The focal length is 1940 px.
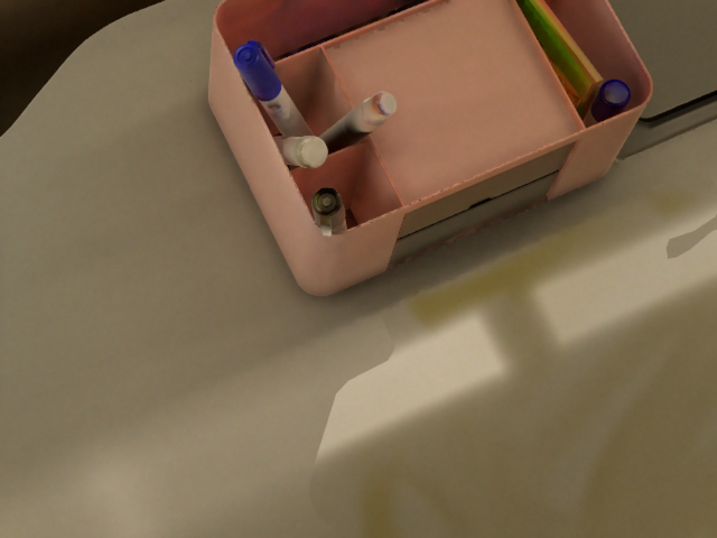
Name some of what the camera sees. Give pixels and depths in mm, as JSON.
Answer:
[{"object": "white capped marker", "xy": [297, 155], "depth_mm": 923}, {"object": "whitish marker", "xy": [369, 114], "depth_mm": 939}, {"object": "blue capped marker", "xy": [294, 127], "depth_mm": 1012}]

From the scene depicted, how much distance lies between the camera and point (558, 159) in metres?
1.01

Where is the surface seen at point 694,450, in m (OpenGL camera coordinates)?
(0.180, -0.097, -1.041)

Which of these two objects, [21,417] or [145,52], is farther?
[145,52]

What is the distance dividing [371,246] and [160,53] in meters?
0.18

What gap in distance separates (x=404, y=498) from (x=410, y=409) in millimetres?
48

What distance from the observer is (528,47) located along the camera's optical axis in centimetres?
100.5

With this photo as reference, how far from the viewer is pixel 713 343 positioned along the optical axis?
1062 millimetres

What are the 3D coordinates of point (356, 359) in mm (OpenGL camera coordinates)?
(-1, -48, -1039)

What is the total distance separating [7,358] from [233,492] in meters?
0.14

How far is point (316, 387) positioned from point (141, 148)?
16.5 cm

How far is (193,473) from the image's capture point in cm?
101.0

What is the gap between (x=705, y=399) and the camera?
1051 millimetres

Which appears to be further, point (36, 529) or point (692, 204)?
point (692, 204)

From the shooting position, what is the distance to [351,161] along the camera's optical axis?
99.1 cm

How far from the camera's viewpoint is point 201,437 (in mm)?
1016

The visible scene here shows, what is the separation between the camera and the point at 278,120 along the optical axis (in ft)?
3.28
